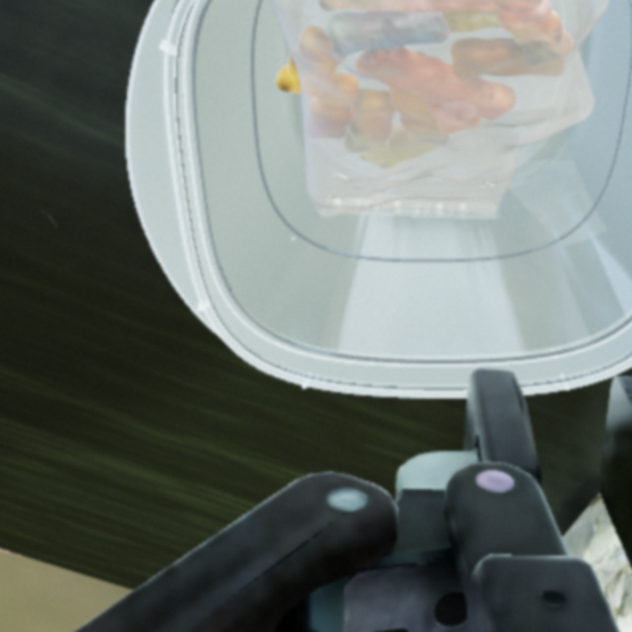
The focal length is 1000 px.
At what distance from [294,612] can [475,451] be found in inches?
1.34

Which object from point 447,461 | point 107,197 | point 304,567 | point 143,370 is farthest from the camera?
point 143,370

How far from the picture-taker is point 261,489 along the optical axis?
1.597 feet

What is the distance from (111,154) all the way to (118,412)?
134mm

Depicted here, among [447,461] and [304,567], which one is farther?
[447,461]

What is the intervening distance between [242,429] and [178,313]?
0.233ft

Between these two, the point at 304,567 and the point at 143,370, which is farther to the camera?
the point at 143,370

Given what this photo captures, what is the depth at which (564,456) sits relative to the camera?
462mm

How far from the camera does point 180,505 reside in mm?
497

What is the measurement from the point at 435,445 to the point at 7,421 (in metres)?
0.20

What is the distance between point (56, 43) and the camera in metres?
0.35

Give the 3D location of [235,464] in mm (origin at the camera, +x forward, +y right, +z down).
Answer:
(476, -38, 70)

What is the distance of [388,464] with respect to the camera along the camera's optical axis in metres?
0.47

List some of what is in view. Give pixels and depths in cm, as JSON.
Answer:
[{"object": "clear plastic package", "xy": [429, 102], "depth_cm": 27.6}]

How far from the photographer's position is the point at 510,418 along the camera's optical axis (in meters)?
0.15

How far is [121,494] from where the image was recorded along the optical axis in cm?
49.4

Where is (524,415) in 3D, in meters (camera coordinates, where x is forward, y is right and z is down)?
(0.148, 0.031, 0.015)

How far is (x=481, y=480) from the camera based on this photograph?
0.402ft
